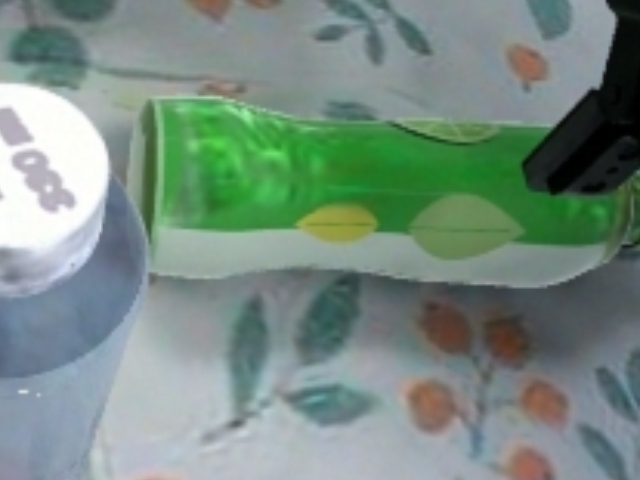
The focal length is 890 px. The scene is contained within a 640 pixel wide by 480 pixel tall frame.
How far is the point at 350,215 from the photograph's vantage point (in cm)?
30.0

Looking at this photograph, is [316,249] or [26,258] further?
[316,249]

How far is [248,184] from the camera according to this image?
0.283 meters

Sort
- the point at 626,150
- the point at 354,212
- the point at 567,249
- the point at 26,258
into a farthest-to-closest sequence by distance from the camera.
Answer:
the point at 567,249 → the point at 354,212 → the point at 626,150 → the point at 26,258

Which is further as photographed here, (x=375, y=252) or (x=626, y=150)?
(x=375, y=252)

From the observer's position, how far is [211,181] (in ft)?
0.913

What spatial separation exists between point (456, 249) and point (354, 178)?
0.046 m

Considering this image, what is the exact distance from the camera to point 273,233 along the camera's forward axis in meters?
0.293

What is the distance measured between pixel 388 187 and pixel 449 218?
0.024 m

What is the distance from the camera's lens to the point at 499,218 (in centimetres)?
31.4

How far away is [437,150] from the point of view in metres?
0.311

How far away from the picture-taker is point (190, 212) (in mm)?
278

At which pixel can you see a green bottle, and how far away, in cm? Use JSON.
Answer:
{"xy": [230, 202], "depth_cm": 28.1}

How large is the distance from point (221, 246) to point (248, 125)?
4.1 centimetres

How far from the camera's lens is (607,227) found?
33.2cm

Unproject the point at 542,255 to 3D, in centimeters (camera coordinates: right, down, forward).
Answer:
(7.9, 0.5, 32.5)

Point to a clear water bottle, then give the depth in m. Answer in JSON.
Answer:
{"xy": [1, 416], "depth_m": 0.159}

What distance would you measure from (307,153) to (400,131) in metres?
0.039

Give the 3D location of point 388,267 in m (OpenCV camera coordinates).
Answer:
(0.024, 0.010, 0.320)
